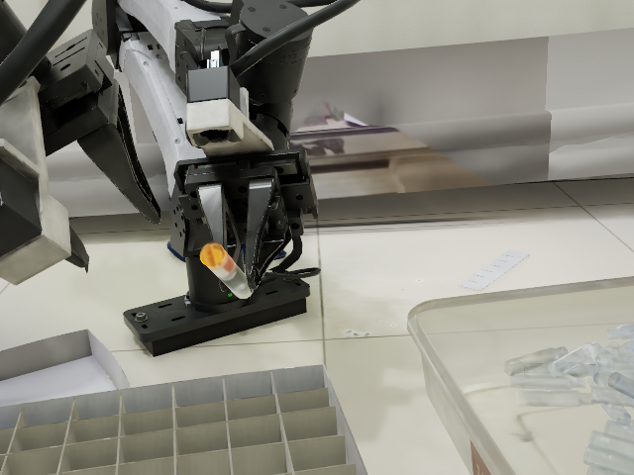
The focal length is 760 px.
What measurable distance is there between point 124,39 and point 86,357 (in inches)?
13.60

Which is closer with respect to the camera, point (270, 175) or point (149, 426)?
point (149, 426)

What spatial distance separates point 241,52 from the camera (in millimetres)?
579

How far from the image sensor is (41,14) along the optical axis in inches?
10.31

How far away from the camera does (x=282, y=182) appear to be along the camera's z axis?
0.580m

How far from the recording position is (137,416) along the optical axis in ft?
0.982

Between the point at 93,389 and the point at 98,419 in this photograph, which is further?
the point at 93,389

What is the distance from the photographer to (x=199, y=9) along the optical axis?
71.4 centimetres

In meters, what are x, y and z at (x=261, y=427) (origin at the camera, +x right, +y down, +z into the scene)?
(-0.021, 0.072, 0.290)

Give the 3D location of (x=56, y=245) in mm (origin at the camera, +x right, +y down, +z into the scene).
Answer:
(-106, 3, 310)

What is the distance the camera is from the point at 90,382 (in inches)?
28.94

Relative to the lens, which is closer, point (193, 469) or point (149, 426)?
point (193, 469)

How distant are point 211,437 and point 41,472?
6.3cm

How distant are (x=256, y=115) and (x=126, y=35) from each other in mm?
301

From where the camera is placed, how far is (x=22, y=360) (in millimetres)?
755

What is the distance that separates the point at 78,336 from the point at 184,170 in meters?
0.292

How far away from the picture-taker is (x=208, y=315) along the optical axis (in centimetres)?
80.0

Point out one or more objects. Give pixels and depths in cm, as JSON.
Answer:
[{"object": "orange-capped vial", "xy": [229, 271], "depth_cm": 48.4}, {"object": "glass phial", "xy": [532, 358], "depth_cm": 67.7}, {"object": "glass vial", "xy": [556, 397], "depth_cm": 64.5}, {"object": "white slotted strip", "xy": [503, 268], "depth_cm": 94.9}]
